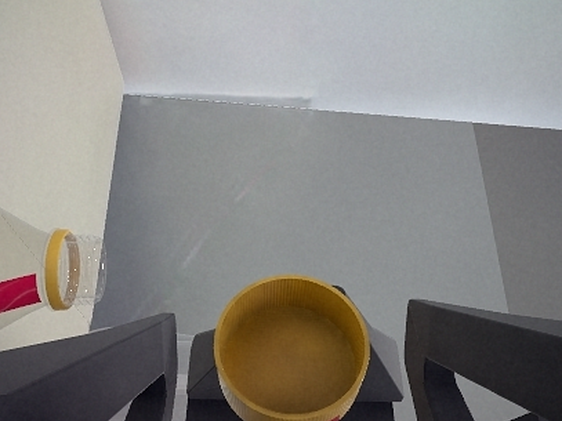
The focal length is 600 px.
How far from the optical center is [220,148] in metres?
0.998

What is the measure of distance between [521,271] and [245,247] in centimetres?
44.4

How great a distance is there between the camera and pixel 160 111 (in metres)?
1.014

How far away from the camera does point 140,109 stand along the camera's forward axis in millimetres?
1009

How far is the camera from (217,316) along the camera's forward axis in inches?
34.15

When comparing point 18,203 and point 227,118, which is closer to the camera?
point 18,203

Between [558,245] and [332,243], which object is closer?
[332,243]

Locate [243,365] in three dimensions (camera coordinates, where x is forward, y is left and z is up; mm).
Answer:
(124, 8, -32)

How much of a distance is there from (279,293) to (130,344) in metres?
0.047

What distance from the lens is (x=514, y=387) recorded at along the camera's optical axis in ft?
0.251

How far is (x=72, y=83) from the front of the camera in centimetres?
68.9

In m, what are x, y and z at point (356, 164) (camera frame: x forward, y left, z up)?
(1.024, -0.128, 0.077)

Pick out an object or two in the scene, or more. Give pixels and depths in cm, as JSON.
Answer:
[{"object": "yellow bottle cap", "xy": [276, 376], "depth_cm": 12.3}]

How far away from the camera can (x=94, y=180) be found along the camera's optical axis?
786mm

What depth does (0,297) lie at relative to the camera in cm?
21.2

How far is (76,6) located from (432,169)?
62.8 centimetres

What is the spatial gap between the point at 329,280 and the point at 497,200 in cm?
33.8

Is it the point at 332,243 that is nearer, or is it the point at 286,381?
the point at 286,381
